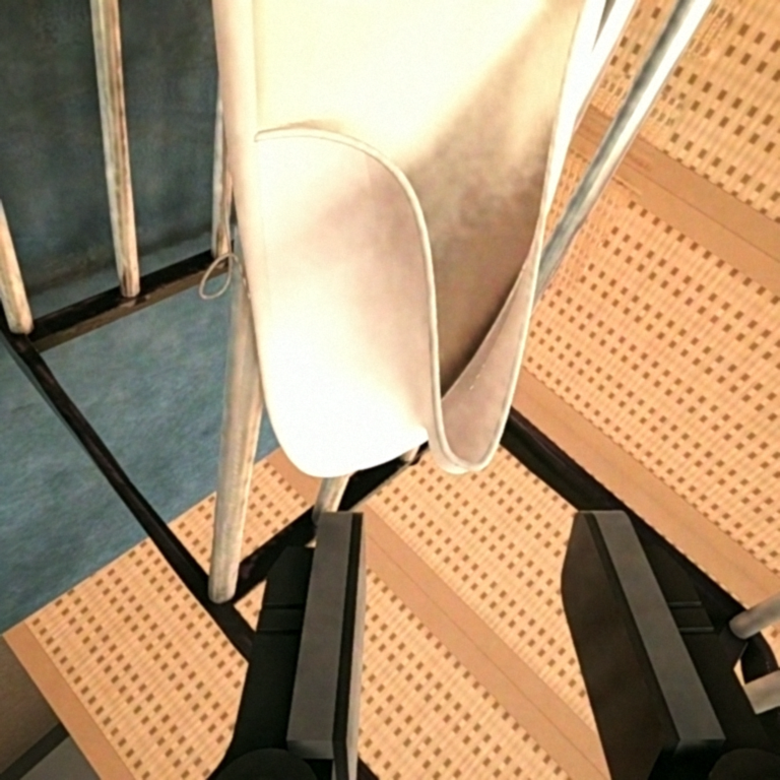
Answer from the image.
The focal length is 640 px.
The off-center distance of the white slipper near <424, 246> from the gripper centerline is 0.7 cm to the left.
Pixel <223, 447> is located 8.8 cm from the end effector's fingertips.
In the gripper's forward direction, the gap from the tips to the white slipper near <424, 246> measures 3.1 cm.
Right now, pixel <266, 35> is 8.2 cm from the gripper tips.
